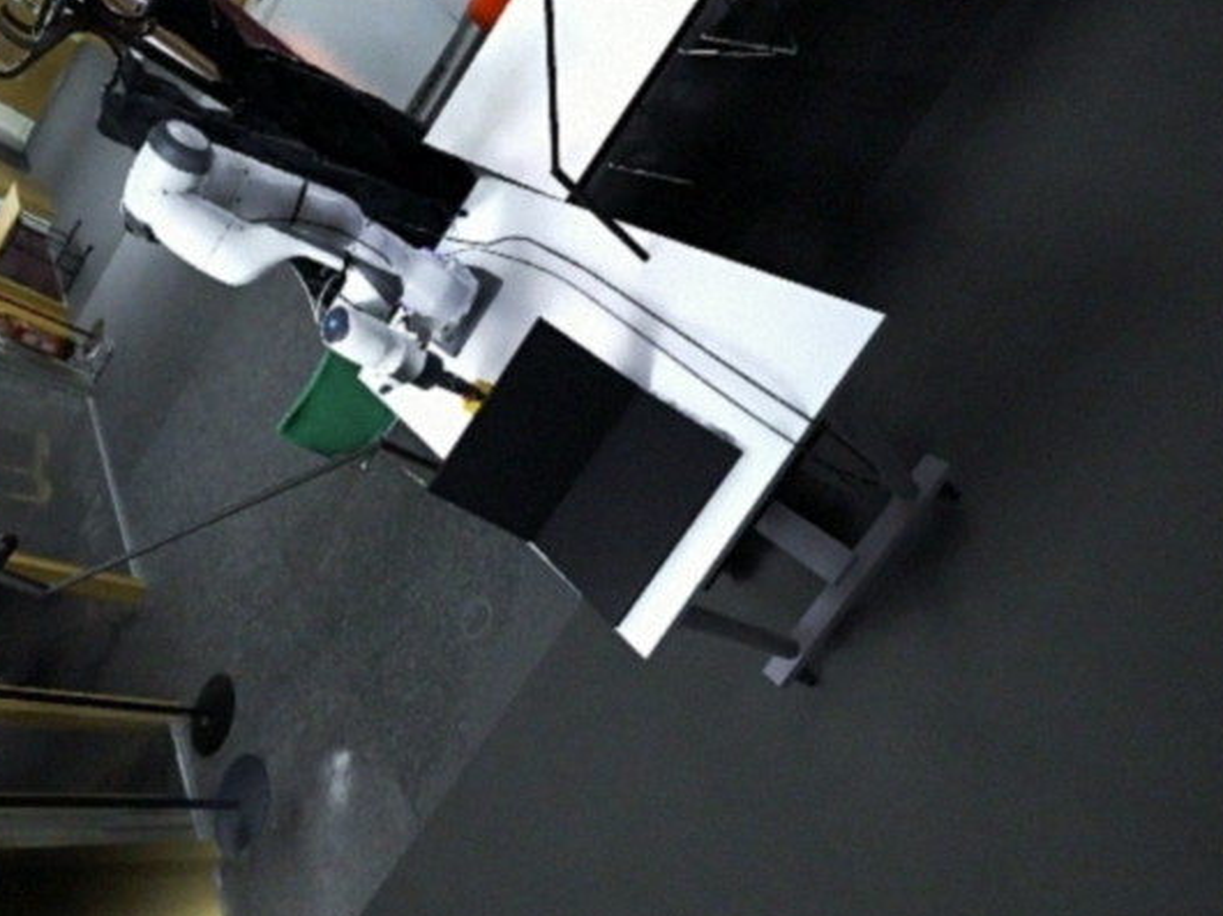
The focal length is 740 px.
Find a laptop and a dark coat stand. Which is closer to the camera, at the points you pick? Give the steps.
Laptop: at (554, 487), depth ~ 129.5 cm
Dark coat stand: at (91, 12), depth ~ 181.2 cm
Depths: 129.5 < 181.2
Answer: laptop
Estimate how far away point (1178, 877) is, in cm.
119.9
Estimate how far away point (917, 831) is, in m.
1.447
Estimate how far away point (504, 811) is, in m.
2.090
